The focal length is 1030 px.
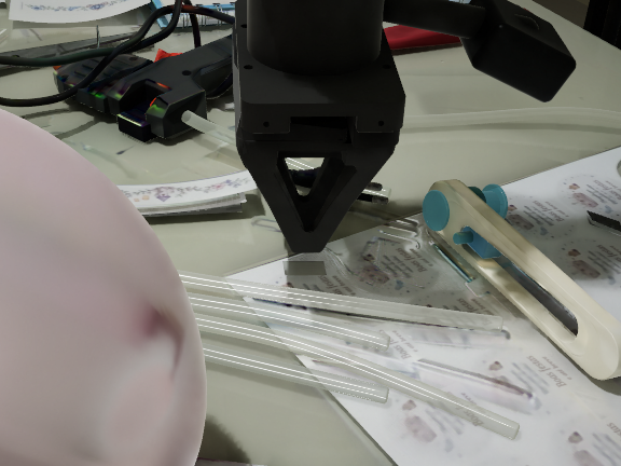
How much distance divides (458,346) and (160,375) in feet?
0.65

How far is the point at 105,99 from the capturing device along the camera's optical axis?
60.7cm

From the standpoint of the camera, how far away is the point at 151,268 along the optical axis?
30.8 cm

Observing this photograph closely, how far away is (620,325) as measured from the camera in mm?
441

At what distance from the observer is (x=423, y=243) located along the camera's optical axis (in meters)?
0.53

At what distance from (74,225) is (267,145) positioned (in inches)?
6.14

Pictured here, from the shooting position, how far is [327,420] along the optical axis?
16.80 inches

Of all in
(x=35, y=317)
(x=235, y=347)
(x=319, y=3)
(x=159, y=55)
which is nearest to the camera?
(x=35, y=317)

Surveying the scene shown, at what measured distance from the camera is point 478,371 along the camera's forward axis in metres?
0.45

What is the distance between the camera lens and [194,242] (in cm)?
52.4

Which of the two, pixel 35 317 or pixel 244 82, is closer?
pixel 35 317

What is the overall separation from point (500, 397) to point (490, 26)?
156mm

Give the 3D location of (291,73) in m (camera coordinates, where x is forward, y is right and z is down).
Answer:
(0.417, -0.008, -0.064)

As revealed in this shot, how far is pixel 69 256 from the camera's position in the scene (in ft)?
0.90

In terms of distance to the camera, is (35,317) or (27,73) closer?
(35,317)

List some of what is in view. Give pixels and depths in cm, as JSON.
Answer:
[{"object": "floral paper strip", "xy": [190, 192], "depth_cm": 54.1}, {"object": "cream circle cutter", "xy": [477, 229], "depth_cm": 50.5}, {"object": "clear glue stick", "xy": [220, 286], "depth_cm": 48.0}]

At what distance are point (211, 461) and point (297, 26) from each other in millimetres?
170

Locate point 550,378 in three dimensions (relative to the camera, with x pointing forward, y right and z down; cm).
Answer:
(45.0, 10.5, 6.3)
